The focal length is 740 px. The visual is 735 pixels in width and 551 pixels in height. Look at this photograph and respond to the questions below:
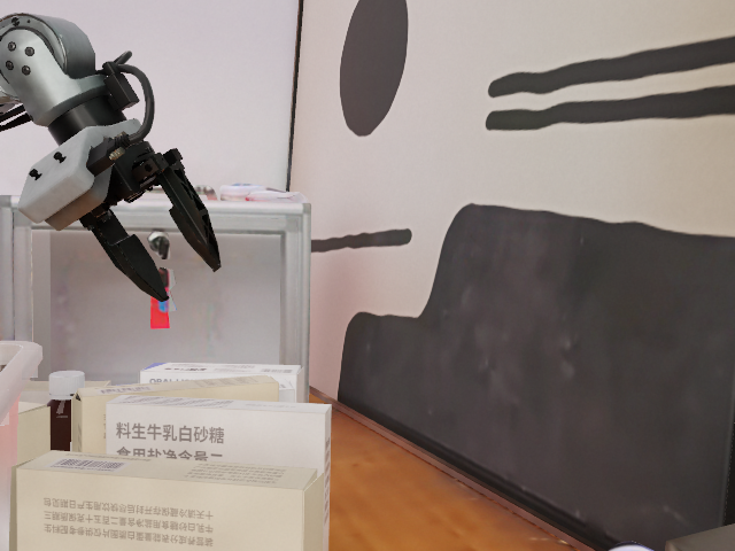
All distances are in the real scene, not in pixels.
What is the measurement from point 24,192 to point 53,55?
0.314 feet

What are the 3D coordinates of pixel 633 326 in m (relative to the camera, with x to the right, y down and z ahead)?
(0.178, 0.034, 0.496)

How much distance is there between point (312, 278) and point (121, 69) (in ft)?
1.846

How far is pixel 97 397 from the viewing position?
0.529 meters

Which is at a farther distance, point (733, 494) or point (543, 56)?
point (543, 56)

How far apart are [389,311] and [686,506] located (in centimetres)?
41.7

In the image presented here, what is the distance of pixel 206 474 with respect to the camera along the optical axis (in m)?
0.367

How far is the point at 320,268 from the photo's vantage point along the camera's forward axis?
39.72 inches

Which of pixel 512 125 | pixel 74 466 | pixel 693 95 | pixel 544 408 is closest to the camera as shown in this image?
pixel 74 466

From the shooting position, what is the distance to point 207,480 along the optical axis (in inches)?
14.11

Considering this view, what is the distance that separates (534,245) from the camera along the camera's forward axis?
0.595m

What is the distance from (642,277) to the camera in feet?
1.611

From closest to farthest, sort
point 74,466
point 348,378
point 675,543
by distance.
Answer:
point 675,543
point 74,466
point 348,378

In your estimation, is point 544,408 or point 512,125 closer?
point 544,408

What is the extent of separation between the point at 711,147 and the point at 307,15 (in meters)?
0.799

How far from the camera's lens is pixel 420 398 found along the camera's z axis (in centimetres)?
74.5

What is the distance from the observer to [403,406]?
77.6 cm

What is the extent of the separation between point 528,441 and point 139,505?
0.330 meters

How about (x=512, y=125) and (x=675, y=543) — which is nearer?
(x=675, y=543)

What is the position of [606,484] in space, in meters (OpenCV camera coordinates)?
(0.165, 0.144, 0.509)

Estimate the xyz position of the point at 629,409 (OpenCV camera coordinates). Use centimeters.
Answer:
(17.6, 9.0, 49.4)

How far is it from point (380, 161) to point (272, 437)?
1.481ft

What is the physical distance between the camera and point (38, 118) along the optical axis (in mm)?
483
